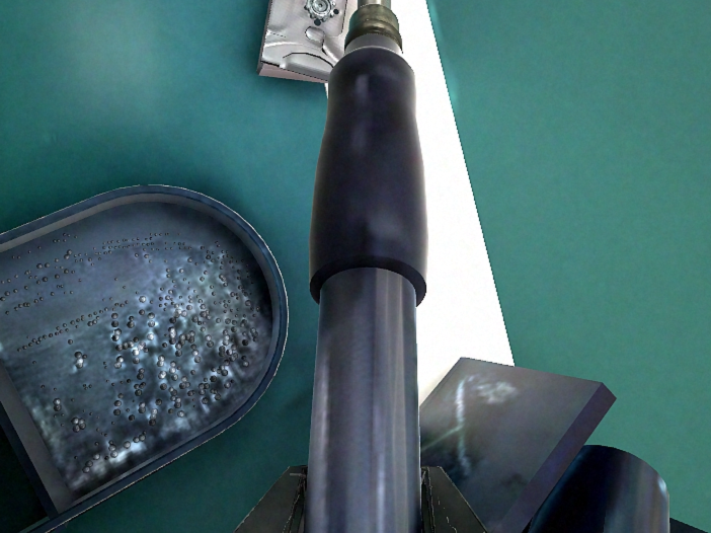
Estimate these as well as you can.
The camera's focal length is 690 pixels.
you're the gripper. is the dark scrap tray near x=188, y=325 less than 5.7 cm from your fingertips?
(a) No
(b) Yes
a
